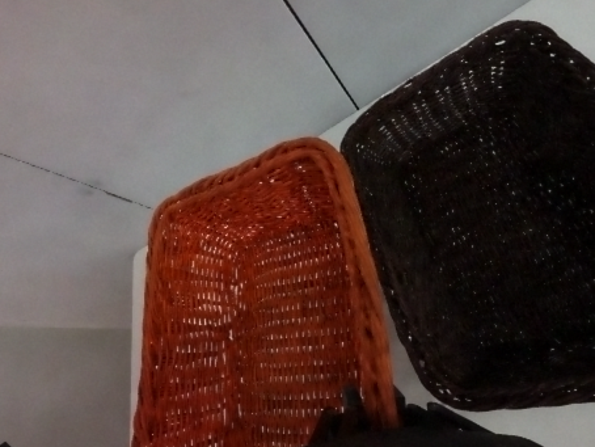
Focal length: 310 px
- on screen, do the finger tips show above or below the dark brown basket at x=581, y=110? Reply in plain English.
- In the picture, the finger tips are below the dark brown basket at x=581, y=110.
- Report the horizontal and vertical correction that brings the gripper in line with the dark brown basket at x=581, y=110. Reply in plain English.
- 18.3 centimeters right and 19.4 centimeters up to line up with the dark brown basket at x=581, y=110.
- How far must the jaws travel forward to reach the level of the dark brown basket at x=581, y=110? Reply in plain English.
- Looks like 5.8 centimeters.
